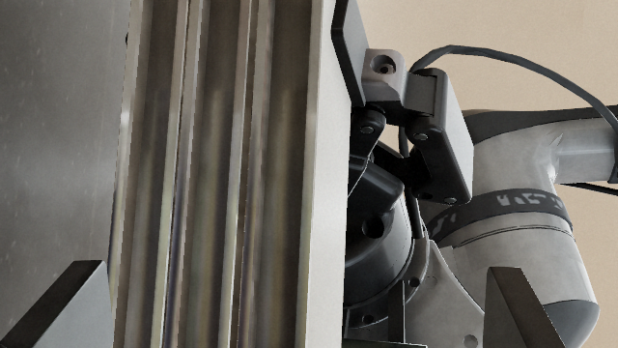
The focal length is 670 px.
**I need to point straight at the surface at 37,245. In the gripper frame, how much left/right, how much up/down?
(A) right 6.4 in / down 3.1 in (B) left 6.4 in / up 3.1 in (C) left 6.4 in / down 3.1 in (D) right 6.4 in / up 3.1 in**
C

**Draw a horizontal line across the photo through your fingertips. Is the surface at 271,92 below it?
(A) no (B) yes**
A

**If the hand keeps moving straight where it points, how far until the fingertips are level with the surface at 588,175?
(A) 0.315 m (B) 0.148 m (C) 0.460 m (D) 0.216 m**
A

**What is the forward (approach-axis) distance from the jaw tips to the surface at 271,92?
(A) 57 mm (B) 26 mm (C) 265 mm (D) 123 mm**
A

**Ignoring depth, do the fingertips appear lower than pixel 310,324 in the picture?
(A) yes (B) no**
B

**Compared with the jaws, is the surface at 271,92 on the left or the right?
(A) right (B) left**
B

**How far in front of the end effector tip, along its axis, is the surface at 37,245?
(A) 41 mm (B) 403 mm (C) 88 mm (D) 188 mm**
D

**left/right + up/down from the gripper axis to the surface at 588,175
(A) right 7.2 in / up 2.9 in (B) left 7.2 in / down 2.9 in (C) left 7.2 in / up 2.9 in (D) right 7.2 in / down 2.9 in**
D

